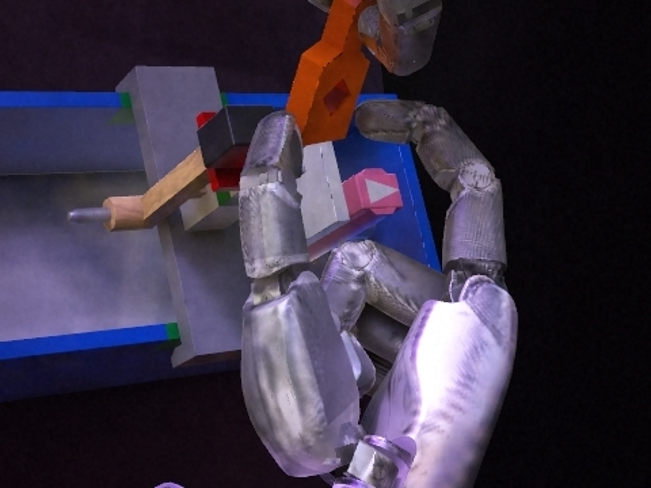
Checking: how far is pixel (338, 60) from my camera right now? around 42.3 centimetres
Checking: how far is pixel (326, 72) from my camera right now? around 42.2 centimetres
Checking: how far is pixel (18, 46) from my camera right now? around 70.1 centimetres
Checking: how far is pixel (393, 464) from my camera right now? around 39.2 centimetres
